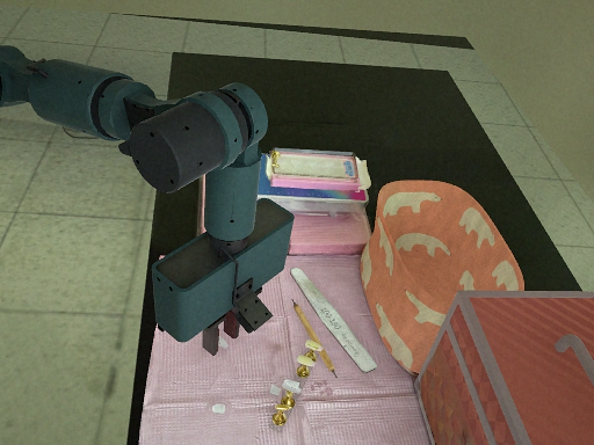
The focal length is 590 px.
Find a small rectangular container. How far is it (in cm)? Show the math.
Position in the image: (346, 160)
Edge pixels: (277, 160), (357, 165)
Size in pixels = √((357 - 277)² + (165 - 160)²) = 80 px
Physical size ≈ 11.5 cm
Distance from the camera = focal length × physical size / size in pixels = 590 × 11.5 / 80 = 84.8 cm
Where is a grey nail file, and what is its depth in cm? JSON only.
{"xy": [314, 298], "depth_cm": 74.9}
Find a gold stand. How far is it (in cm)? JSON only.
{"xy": [302, 372], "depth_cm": 65.3}
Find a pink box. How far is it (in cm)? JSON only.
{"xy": [311, 181], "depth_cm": 81.4}
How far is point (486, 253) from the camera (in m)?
0.715
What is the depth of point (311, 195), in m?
0.812
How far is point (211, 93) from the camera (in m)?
0.447
